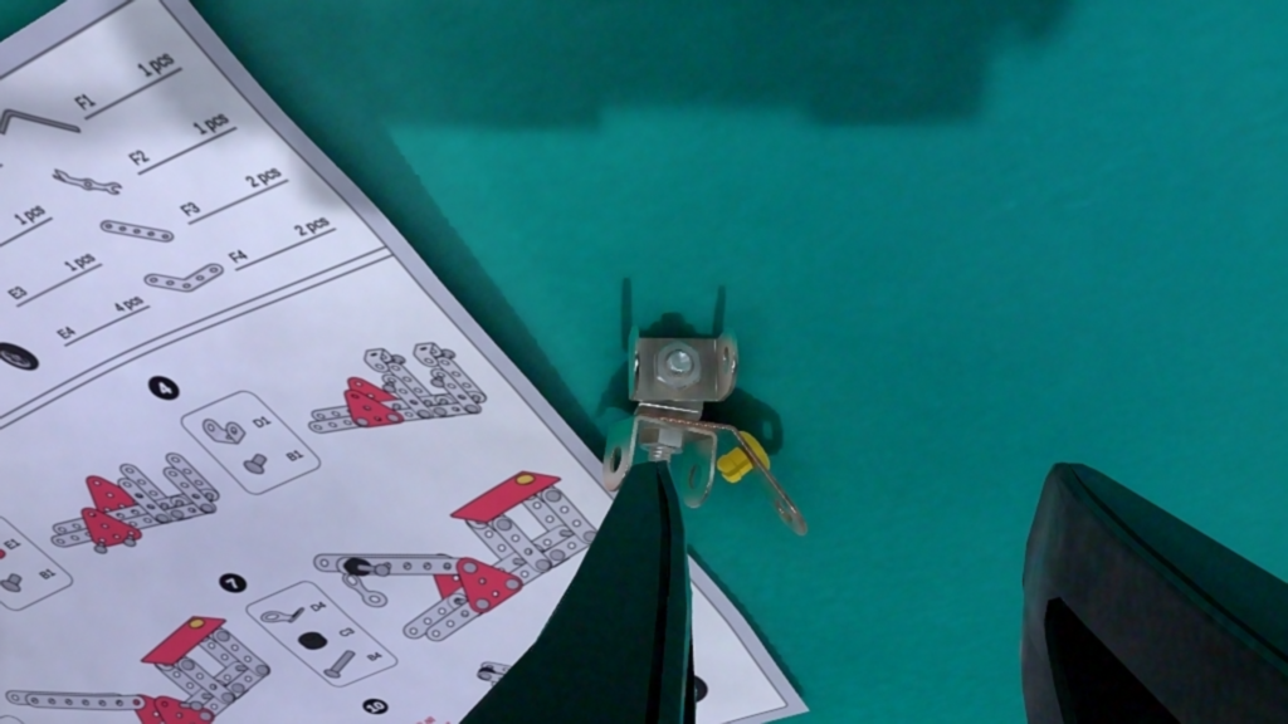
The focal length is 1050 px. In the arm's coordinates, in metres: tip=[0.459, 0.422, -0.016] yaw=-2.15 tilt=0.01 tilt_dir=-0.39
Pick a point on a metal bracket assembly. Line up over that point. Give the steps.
Metal bracket assembly: pixel (671, 382)
Where the gripper would land: (779, 224)
Gap right in the picture ≈ -0.015 m
Gap up in the picture ≈ -0.021 m
Picture right, in the arm's axes = (cos(yaw), sin(yaw)) = (cos(-2.15), sin(-2.15)) = (-0.547, -0.837)
Picture up, in the arm's axes = (-sin(yaw), cos(yaw)) = (0.837, -0.547)
Move = gap right × picture right + gap up × picture up = -0.015 × (-0.547, -0.837) + (-0.021) × (0.837, -0.547) = (-0.009, 0.024) m
New position = tip + move = (0.459, 0.422) + (-0.009, 0.024) = (0.450, 0.446) m
Length of the move = √((-0.009)² + 0.024²) = 0.026 m
Lined up before moving (within 0.02 m)? 0.026 ≥ 0.02, so no
